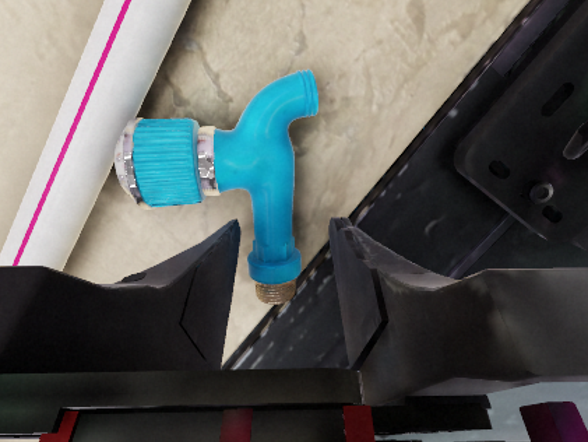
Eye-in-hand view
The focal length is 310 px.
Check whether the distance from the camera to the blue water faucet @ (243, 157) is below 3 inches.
no
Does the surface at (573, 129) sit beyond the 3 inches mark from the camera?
yes
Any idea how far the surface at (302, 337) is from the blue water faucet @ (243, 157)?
about 4.5 inches
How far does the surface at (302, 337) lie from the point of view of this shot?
about 7.4 inches
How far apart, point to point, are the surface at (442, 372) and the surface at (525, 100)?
about 4.8 inches
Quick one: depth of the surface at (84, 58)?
about 4.6 inches
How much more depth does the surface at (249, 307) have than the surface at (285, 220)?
about 1.7 inches
